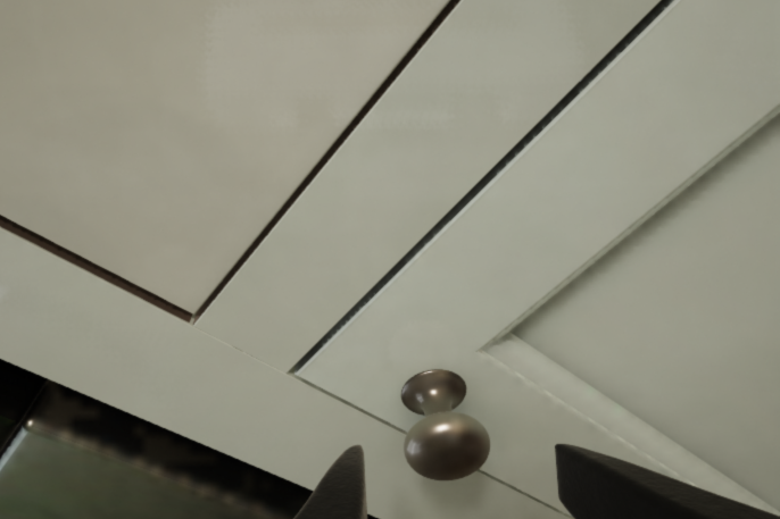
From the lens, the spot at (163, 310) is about 0.17 meters away.
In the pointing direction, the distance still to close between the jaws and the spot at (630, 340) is 0.05 meters.
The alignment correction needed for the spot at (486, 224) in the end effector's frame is 0.01 meters right and 0.07 meters up.
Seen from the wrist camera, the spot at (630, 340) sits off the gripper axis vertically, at 0.03 meters up.
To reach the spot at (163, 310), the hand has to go left.
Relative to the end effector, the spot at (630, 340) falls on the right.
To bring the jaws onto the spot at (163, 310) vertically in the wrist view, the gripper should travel 0.04 meters up.
